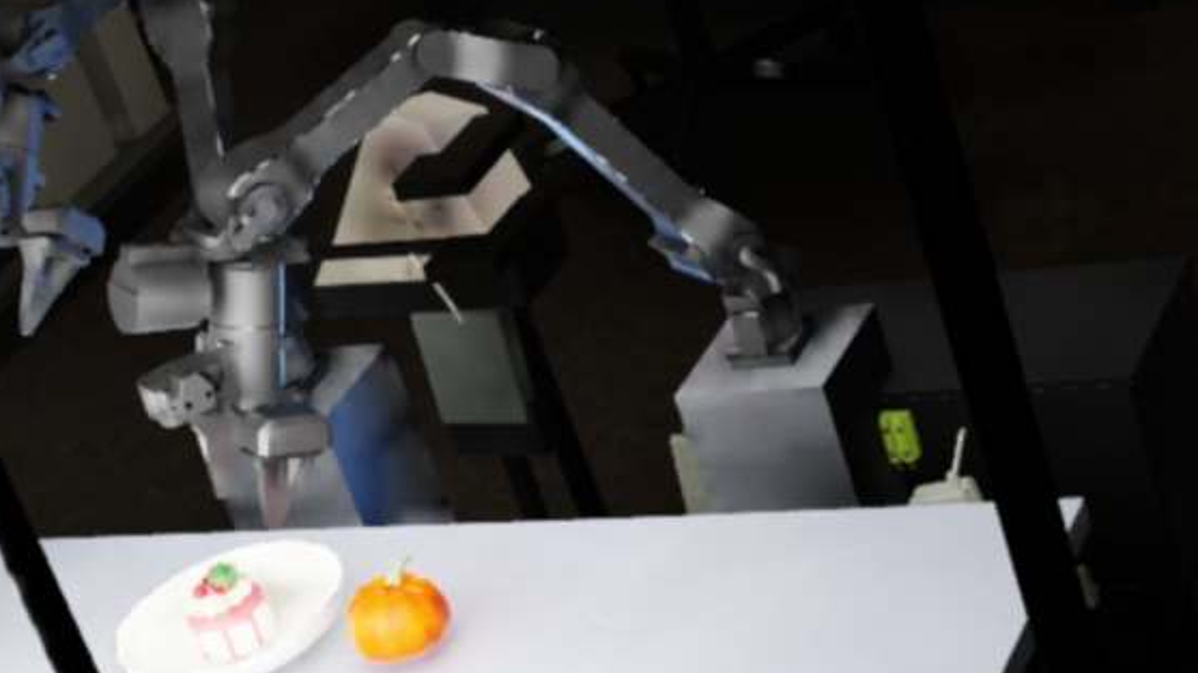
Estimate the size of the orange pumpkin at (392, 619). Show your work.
Physical size ≈ 7.9 cm
Opposite edges: (354, 648), (436, 587)
Apparent size = √((436 - 354)² + (648 - 587)²) = 102 px
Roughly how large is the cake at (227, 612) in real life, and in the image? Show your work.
Physical size ≈ 7.1 cm
Opposite edges: (208, 574), (248, 653)
Apparent size = √((248 - 208)² + (653 - 574)²) = 89 px
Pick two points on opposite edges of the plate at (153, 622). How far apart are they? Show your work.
Physical size ≈ 19.2 cm
Opposite edges: (126, 671), (341, 563)
Apparent size = √((341 - 126)² + (671 - 563)²) = 241 px
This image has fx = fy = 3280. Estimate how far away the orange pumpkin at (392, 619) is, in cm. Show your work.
Depth = focal length × physical size / apparent size = 3280 × 7.9 / 102 = 254.0 cm
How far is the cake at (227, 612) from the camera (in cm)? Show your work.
Depth = focal length × physical size / apparent size = 3280 × 7.1 / 89 = 261.7 cm
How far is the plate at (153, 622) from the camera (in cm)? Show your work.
Depth = focal length × physical size / apparent size = 3280 × 19.2 / 241 = 261.3 cm
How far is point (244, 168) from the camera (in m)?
2.489
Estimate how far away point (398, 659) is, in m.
2.529
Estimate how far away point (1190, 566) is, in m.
2.885
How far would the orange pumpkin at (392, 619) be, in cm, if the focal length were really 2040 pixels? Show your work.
Depth = focal length × physical size / apparent size = 2040 × 7.9 / 102 = 158.0 cm
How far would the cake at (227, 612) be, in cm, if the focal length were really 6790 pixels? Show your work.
Depth = focal length × physical size / apparent size = 6790 × 7.1 / 89 = 541.7 cm
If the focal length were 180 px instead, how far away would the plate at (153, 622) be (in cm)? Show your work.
Depth = focal length × physical size / apparent size = 180 × 19.2 / 241 = 14.3 cm
